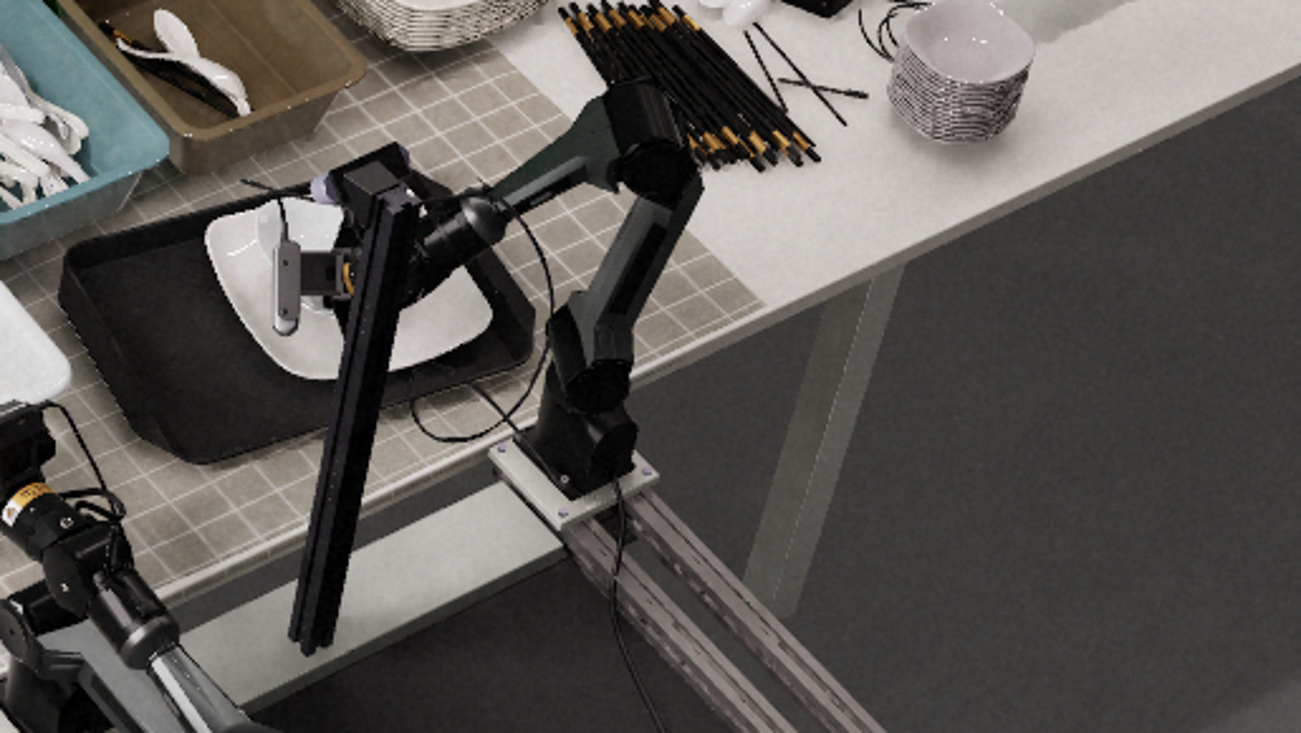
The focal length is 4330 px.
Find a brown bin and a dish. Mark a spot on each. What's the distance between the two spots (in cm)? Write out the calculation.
Brown bin: pixel (274, 24), depth ≈ 442.5 cm
Dish: pixel (978, 26), depth ≈ 449.6 cm
Offset in the image plane ≈ 73.1 cm
Depth offset = 449.6 − 442.5 = 7.1 cm
Straight-line distance = √(offset in the image plane² + depth offset²) = √(73.1² + 7.1²) = 73.4 cm
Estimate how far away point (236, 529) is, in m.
3.996
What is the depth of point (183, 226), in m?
4.238
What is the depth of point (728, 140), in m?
4.452
